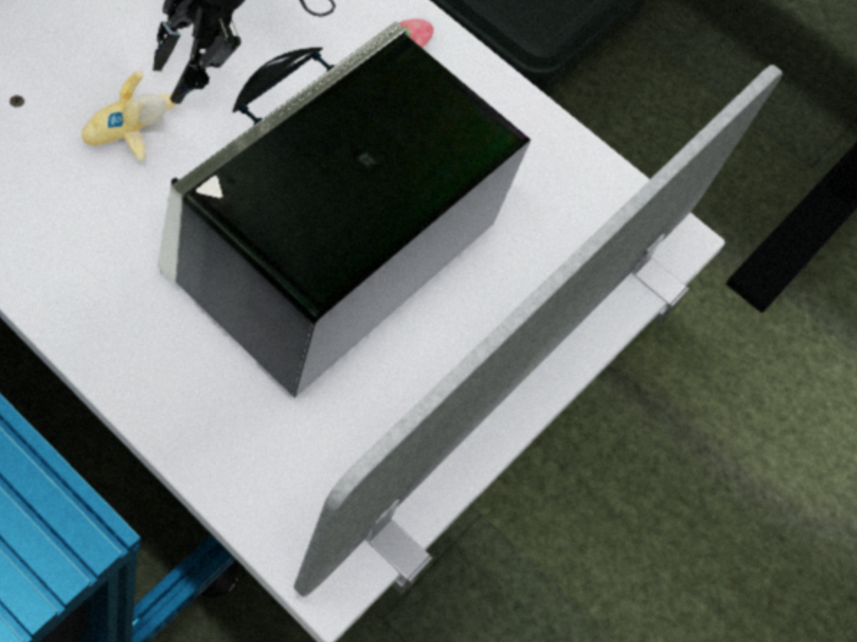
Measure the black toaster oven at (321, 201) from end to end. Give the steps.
True size ≈ 40.3 cm
Opposite edges: (211, 316), (448, 70)
Size in the image = √((448 − 211)² + (316 − 70)²) = 342 px
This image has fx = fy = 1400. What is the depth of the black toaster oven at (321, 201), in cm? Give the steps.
Depth = focal length × true size / size in the image = 1400 × 40.3 / 342 = 165.0 cm
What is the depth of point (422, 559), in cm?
155.1
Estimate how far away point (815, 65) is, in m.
2.830
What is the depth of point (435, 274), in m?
1.733
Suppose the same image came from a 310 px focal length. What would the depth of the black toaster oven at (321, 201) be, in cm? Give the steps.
Depth = focal length × true size / size in the image = 310 × 40.3 / 342 = 36.5 cm
